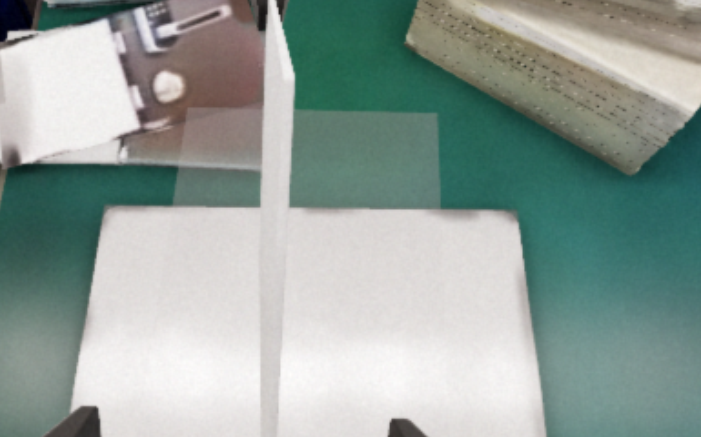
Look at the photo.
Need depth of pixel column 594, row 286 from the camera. The range from the camera to pixel column 594, row 286 is 16.9 inches.
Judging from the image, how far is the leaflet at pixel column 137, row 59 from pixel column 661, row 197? The direct distance between the leaflet at pixel column 137, row 59 and pixel column 661, row 197 works out to 14.0 inches.
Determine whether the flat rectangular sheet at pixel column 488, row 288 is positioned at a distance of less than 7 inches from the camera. nope
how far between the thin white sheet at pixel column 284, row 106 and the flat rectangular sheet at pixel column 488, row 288 Taking depth into account, the thin white sheet at pixel column 284, row 106 and the flat rectangular sheet at pixel column 488, row 288 are 12.4 inches apart.
